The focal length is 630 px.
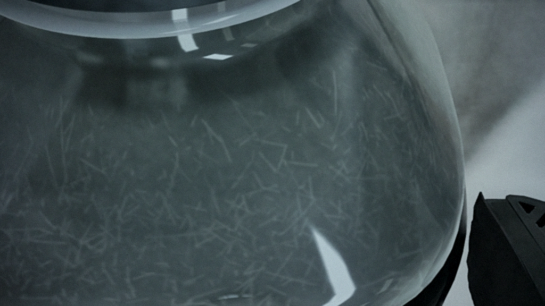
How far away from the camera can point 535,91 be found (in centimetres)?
12.0

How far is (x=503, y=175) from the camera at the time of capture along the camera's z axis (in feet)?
0.457

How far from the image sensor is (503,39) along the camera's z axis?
4.39 inches

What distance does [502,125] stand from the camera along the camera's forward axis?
12.8 centimetres

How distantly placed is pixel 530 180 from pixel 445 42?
0.046 meters

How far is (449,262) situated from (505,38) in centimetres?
5.9

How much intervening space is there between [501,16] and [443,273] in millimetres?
59

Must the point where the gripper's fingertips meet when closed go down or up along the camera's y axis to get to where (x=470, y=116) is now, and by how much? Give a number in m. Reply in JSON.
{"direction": "up", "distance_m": 0.024}

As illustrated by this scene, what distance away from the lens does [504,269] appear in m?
0.107

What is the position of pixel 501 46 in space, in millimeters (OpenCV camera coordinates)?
(41, -19, 113)

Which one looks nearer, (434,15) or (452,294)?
(434,15)

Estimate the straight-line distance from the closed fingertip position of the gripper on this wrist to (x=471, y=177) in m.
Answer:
0.056

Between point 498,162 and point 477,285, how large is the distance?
0.097 feet

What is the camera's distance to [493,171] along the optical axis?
139 mm

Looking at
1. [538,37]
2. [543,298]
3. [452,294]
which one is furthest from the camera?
[452,294]

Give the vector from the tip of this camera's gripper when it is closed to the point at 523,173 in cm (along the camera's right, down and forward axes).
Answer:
(6.4, -1.3, 1.2)

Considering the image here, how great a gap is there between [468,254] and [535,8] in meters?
0.049

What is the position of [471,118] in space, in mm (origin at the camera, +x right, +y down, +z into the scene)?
(40, -7, 127)

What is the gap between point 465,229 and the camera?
0.070m

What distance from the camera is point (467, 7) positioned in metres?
0.107

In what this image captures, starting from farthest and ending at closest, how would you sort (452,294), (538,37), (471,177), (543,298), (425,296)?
1. (452,294)
2. (471,177)
3. (538,37)
4. (543,298)
5. (425,296)

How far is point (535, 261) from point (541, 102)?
0.037 m

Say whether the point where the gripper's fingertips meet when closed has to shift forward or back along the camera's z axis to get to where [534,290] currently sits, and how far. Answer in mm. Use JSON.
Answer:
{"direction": "back", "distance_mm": 33}

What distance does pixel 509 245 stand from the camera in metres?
0.104

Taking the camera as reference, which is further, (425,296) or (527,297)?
(527,297)

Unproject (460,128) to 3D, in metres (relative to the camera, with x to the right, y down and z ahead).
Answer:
(0.039, -0.005, 0.129)
